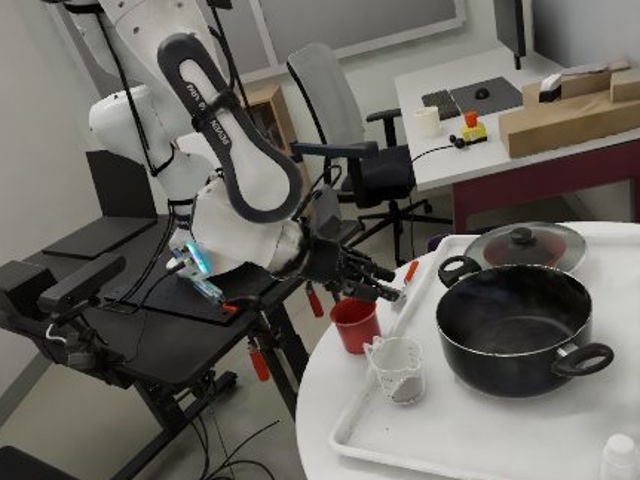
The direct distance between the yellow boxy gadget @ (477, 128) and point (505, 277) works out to 102.7 cm.
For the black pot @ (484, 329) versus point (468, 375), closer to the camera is point (468, 375).
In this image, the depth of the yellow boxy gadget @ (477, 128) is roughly 181.0 cm.
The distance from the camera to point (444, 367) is 87.1 cm.
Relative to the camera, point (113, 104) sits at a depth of 101.9 cm.
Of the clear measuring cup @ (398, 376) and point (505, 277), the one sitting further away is point (505, 277).
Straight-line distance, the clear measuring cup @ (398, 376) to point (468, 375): 10.8 cm.
